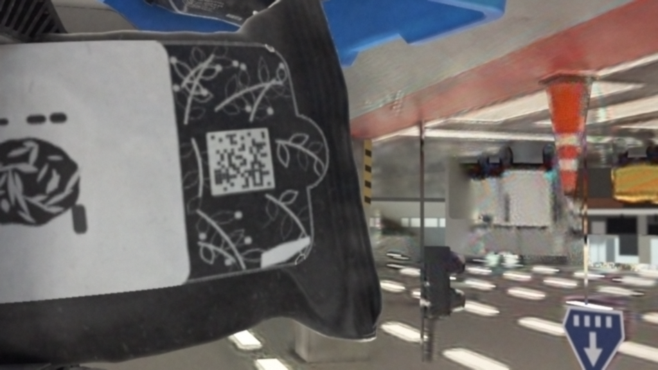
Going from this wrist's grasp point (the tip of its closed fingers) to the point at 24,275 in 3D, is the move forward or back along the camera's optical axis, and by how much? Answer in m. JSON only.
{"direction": "back", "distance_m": 0.028}

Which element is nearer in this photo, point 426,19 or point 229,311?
point 229,311

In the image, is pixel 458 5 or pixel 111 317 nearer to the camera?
pixel 111 317

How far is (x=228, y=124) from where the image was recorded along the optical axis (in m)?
0.17

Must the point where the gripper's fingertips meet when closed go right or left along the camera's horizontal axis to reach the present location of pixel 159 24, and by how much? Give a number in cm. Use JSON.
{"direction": "left", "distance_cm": 7.9}

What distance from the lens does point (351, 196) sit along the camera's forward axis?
18.6 centimetres

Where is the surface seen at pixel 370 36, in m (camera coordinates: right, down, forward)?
(0.034, -0.123, 0.628)

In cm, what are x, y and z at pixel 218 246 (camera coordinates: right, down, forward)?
(-2.5, 1.4, 17.1)

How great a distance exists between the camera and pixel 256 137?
0.570 feet

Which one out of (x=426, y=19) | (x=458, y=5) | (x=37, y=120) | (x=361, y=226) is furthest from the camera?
(x=426, y=19)

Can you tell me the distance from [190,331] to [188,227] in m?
0.03

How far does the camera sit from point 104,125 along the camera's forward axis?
16.3cm

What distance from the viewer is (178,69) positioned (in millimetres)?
167

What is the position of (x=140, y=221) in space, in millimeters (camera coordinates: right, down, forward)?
(-42, 8, 167)

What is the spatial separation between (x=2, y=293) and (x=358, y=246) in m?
0.08

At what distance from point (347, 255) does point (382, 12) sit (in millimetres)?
450

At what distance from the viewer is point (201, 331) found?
0.583 feet

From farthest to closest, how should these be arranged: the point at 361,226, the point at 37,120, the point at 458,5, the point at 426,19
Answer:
the point at 426,19, the point at 458,5, the point at 361,226, the point at 37,120

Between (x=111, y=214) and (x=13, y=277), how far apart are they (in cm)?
2.5

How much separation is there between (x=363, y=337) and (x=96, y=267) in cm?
6.7

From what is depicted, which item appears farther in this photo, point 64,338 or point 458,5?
point 458,5

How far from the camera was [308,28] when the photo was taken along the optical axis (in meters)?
0.19

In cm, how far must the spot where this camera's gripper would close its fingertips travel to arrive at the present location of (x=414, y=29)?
42.8

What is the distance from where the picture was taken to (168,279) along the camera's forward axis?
0.17 m

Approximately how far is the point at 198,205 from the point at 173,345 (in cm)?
3.5

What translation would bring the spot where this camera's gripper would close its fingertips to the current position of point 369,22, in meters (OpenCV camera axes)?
(0.107, -0.140, 0.431)

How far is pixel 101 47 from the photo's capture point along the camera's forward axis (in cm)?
16.2
